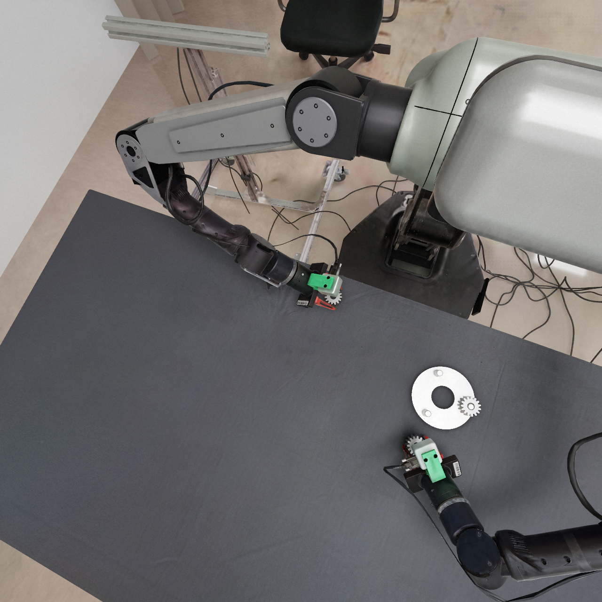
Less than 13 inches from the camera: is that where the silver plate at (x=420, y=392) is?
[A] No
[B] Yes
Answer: A
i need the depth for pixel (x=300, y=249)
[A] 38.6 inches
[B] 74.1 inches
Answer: B
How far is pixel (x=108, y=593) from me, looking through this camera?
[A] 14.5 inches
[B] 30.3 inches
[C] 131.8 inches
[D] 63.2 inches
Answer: B
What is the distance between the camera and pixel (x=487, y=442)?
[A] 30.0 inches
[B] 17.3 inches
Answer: A
